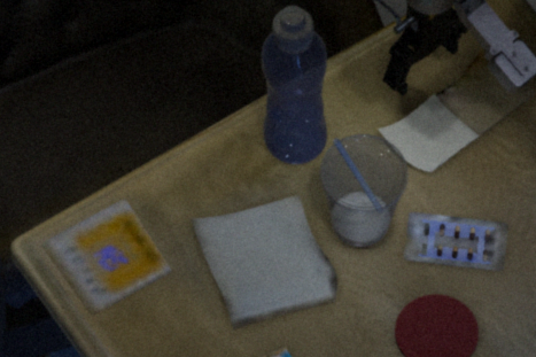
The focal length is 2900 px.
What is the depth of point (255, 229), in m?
3.092
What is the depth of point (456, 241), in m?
3.109
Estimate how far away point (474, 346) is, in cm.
304.9
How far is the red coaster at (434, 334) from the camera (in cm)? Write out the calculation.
Real size ≈ 8.8 cm
Edges: (395, 332), (478, 332)
Size in pixels = 478 - 395 = 83 px
Depth = focal length * real size / size in pixels = 2900 * 8.8 / 83 = 307.5 cm
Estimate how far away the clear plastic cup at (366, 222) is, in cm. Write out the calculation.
Real size ≈ 6.4 cm
Edges: (330, 221), (390, 223)
Size in pixels = sqrt((390 - 330)^2 + (223 - 221)^2) = 60 px
Depth = focal length * real size / size in pixels = 2900 * 6.4 / 60 = 309.3 cm
